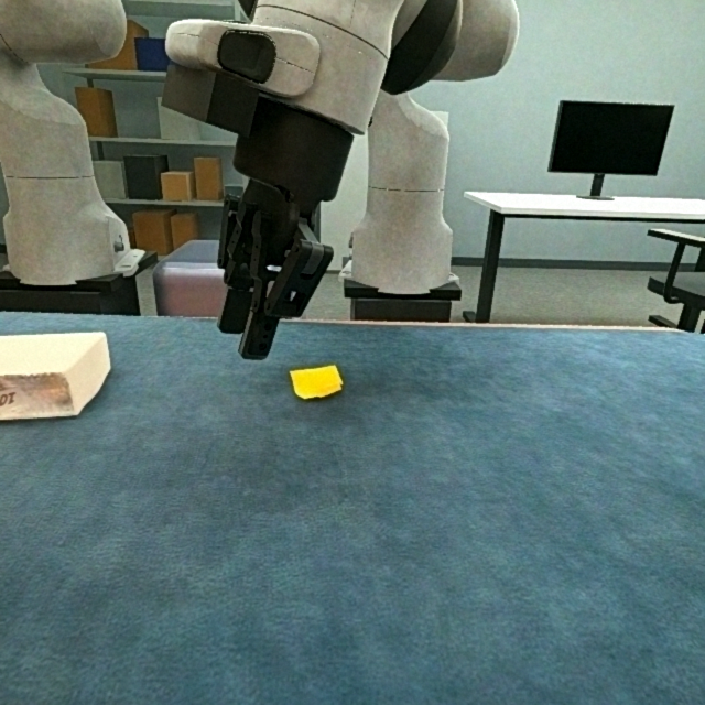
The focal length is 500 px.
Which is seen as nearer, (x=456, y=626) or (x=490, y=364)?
(x=456, y=626)

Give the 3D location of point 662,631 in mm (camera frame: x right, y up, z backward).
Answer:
(147, -132, -237)

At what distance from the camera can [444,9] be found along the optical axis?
1.238 ft

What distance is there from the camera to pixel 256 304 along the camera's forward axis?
1.148 ft

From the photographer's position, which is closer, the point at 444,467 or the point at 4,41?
the point at 444,467

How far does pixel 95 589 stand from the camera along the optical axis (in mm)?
247

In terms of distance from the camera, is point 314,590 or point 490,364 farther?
point 490,364

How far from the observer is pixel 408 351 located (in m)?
0.54

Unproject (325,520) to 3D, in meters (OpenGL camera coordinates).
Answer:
(-0.016, -0.100, -0.298)

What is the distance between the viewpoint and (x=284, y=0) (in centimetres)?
28.3

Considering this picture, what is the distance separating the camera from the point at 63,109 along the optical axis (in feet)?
2.15

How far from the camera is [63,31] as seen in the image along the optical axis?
0.59 metres

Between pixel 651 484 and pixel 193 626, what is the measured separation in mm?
301

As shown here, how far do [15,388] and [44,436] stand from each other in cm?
4.6

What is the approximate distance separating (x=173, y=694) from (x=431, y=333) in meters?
0.46

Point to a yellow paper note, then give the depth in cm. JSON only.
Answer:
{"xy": [323, 382], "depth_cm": 46.5}

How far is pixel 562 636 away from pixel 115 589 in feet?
0.71

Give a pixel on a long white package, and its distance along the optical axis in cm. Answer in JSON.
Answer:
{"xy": [44, 378], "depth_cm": 37.7}

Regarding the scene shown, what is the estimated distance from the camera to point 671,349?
57.5cm
